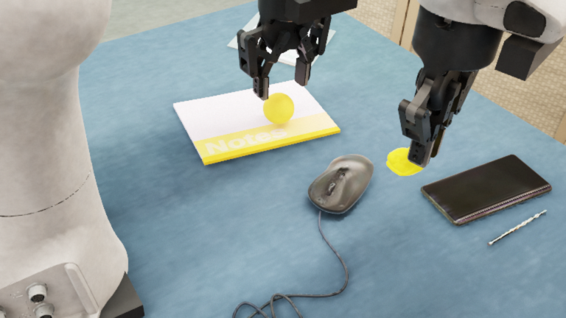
Query: Looking at this photo, is the computer mouse at x=344, y=188 or the yellow ball at x=273, y=109 farther from where the picture was taken?
Result: The yellow ball
Query: In this image, which is closer: the surface at x=520, y=4 or the black cable at x=334, y=251?
Result: The surface at x=520, y=4
Query: Check the photo: how much farther is the surface at x=492, y=92 than the black smartphone at x=458, y=193? Roughly is fine.
Result: Roughly 78 centimetres
Query: Which is farther from the spot the photo was taken from, the surface at x=251, y=6 or the surface at x=362, y=280?
Result: The surface at x=251, y=6
Query: Length of the straight line joining the computer mouse at x=344, y=188 and the black smartphone at x=458, y=193? Roughly is fine.
Result: Roughly 15 centimetres
Query: Distance of the surface at x=483, y=172 from the lens? Roughly is fine.
Result: Roughly 75 centimetres
Query: Roughly how far is the yellow ball at x=273, y=109 from the black cable at x=334, y=251 in the actual scene? Roughly is fine.
Result: Roughly 24 centimetres
Query: How much distance separates the camera from the surface at x=258, y=287? Roughly is fine.
Result: Roughly 60 centimetres
